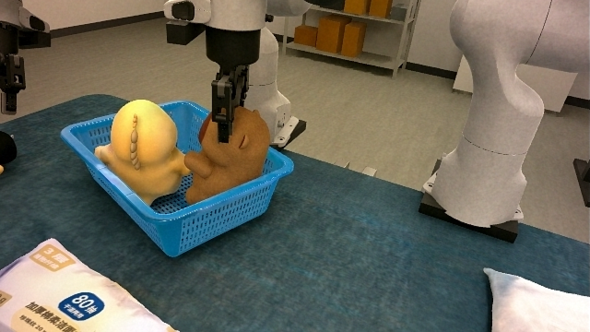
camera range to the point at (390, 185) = 86.0 cm
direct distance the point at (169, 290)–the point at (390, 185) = 49.5 cm
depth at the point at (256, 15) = 52.5 cm
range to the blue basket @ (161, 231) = 57.0 cm
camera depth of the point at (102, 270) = 58.4 cm
